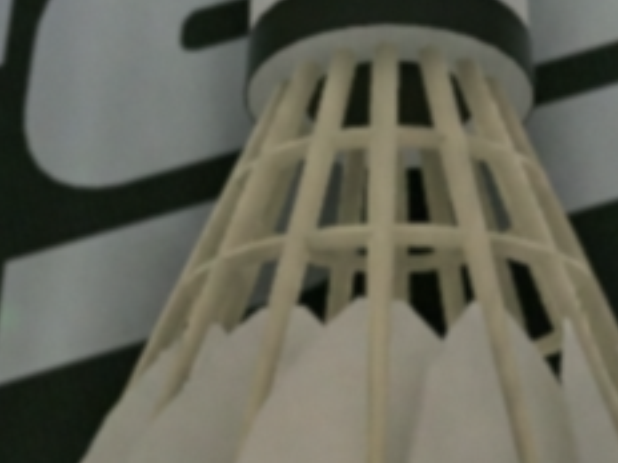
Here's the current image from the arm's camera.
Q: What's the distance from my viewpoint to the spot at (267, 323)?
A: 0.079m
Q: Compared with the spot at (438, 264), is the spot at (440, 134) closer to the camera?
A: Yes
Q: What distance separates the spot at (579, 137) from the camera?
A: 0.121m
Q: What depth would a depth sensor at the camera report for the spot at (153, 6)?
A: 0.128m
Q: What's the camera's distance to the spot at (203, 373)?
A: 0.078m
